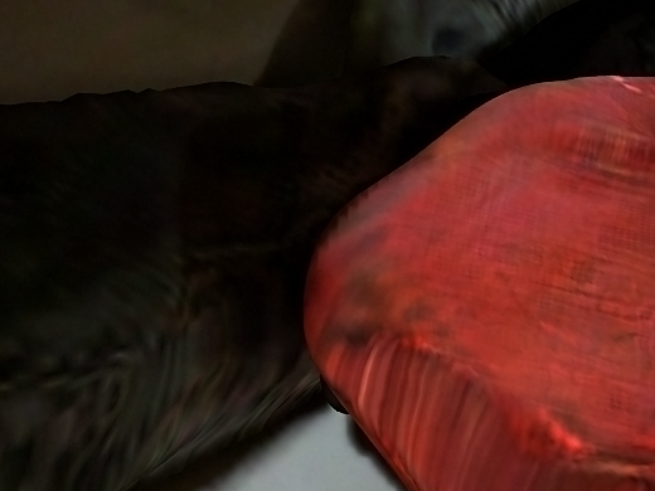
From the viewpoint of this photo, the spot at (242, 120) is 31.1 cm away.
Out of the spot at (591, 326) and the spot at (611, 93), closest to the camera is the spot at (591, 326).
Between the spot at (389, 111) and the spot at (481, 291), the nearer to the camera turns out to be the spot at (481, 291).
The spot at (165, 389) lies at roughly 26.3 cm from the camera.
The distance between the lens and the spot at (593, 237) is 26.6 cm.
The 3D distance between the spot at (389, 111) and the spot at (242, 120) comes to 4.3 cm.
